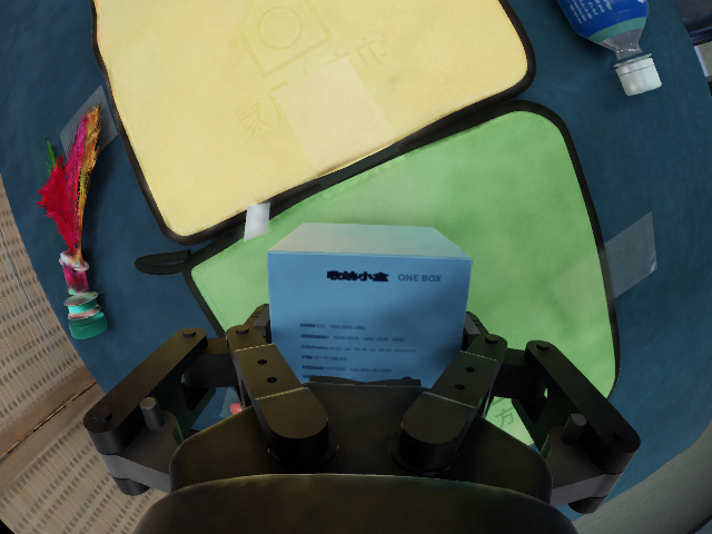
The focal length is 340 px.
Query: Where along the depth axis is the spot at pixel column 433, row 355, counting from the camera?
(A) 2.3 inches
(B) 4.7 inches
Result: (B)
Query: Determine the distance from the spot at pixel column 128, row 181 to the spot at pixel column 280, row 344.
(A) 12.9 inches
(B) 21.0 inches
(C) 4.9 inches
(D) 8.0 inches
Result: (D)
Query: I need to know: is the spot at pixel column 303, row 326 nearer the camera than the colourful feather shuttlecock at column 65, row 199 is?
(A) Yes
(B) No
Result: (A)
